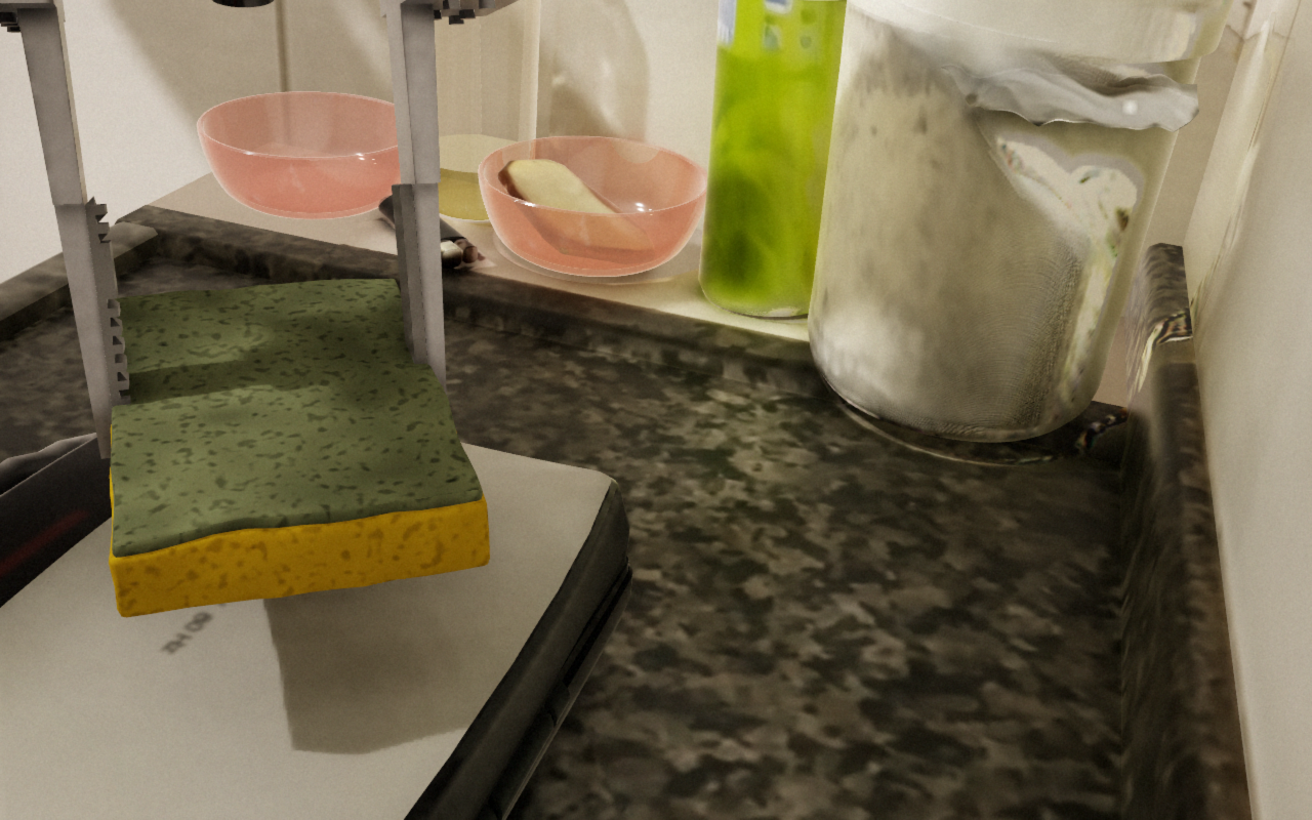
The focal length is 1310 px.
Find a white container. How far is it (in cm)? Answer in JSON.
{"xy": [1126, 108], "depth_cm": 46.0}
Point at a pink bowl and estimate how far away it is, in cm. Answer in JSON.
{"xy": [650, 186], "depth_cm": 71.8}
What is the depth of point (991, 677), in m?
0.427
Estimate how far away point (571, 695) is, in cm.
36.1
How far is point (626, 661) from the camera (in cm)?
41.9
